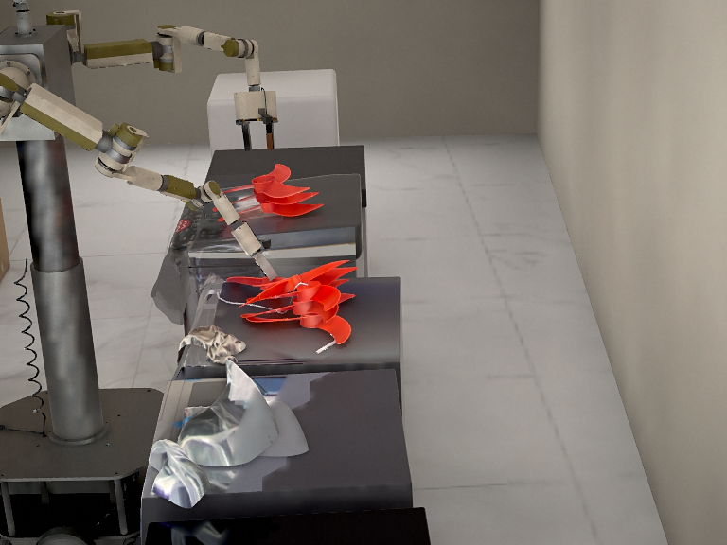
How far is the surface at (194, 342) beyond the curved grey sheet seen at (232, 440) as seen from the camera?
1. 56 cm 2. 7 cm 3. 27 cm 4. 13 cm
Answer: 1.
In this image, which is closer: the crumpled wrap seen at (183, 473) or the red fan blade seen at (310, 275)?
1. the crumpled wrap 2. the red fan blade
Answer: 1.
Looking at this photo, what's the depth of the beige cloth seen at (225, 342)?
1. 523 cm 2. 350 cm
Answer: 2.
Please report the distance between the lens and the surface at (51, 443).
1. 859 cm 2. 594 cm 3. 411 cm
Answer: 3.
